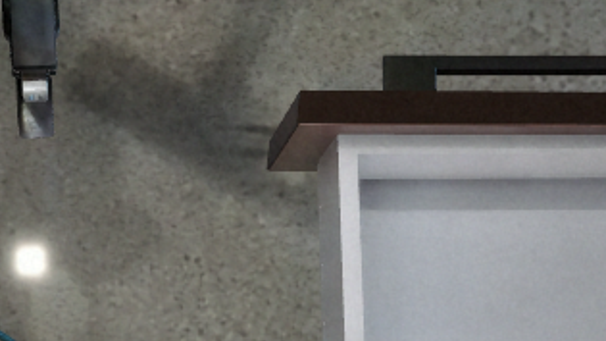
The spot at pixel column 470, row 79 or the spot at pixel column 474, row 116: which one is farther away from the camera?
the spot at pixel column 470, row 79
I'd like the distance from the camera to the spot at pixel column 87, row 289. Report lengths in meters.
1.94 m
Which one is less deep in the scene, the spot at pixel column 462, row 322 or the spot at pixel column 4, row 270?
the spot at pixel column 462, row 322
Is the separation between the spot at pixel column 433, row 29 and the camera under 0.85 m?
nope
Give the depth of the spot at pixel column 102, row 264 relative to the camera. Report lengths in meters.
1.95 m
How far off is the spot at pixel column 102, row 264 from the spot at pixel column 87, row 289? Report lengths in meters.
0.03 m
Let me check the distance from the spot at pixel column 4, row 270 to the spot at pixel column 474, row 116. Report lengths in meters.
0.87 m
